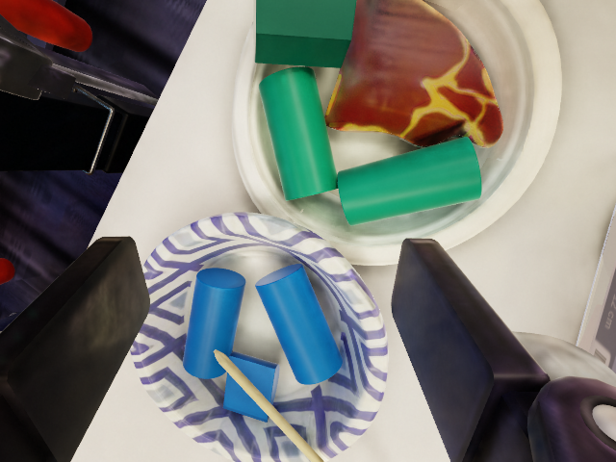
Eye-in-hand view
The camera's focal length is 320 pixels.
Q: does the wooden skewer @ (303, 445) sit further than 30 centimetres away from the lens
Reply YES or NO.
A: NO
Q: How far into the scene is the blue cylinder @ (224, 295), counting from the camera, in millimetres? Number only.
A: 178
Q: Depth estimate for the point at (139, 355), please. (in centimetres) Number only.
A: 18.7
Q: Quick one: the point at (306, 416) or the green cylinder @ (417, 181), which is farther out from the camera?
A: point at (306, 416)
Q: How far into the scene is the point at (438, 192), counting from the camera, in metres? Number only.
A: 0.148
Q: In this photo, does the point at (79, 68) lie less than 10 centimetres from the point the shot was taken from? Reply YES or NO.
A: NO
